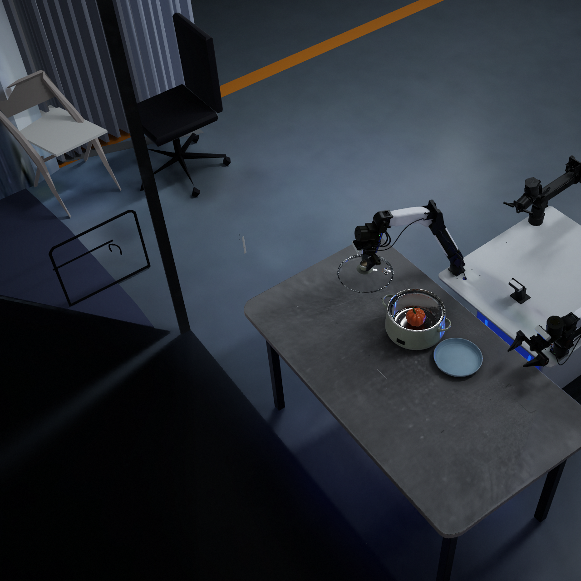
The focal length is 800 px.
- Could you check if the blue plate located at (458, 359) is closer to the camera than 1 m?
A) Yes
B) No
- B) No
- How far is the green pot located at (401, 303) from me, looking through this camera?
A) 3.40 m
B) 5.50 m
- A) 3.40 m
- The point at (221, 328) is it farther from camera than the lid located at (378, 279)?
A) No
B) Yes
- B) Yes
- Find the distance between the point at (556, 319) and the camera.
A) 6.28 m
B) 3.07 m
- B) 3.07 m
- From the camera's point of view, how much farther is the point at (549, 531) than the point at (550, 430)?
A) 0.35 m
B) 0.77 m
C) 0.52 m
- C) 0.52 m
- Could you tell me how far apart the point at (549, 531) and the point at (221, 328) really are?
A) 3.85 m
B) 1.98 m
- B) 1.98 m
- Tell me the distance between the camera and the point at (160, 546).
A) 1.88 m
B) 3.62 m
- B) 3.62 m
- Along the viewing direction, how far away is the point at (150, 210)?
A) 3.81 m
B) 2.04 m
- A) 3.81 m
